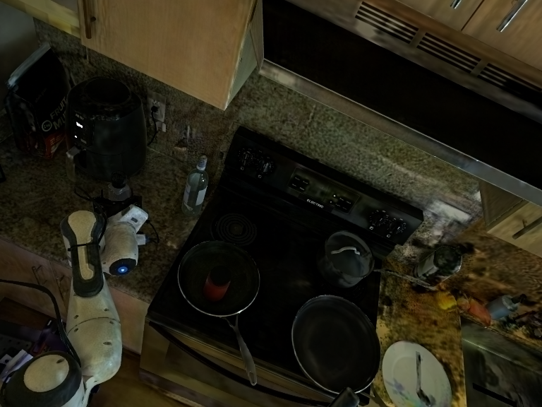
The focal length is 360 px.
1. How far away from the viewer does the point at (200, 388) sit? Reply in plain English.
Depth: 156 cm.
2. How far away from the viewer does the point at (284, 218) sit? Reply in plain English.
Depth: 148 cm.
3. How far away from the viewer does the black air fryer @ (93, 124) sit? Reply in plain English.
Depth: 117 cm.
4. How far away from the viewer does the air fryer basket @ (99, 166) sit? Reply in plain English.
Depth: 129 cm.
